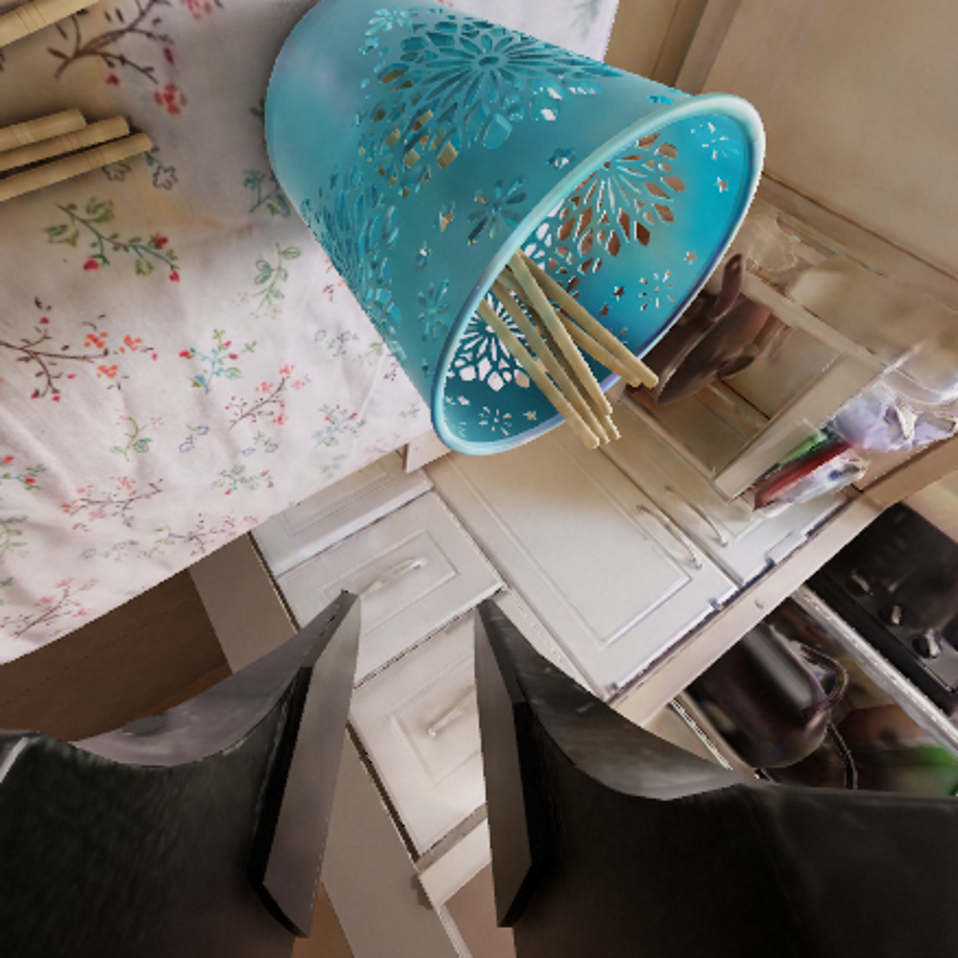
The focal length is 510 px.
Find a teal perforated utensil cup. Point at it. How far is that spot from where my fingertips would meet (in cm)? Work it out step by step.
Where the fingertips would meet: at (414, 596), depth ≈ 13.4 cm
Teal perforated utensil cup: at (418, 324), depth ≈ 14.7 cm
Ahead = object depth - fingertip depth = 14.7 - 13.4 = 1.3 cm
Right of the fingertips ≈ 0.1 cm
Down from the fingertips ≈ -7.4 cm
Total distance = √(ahead² + right² + down²) = √(1.3² + 0.1² + (-7.4)²) = 7.5 cm
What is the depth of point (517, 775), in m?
0.07
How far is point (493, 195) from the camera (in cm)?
12.5
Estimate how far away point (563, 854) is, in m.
0.06
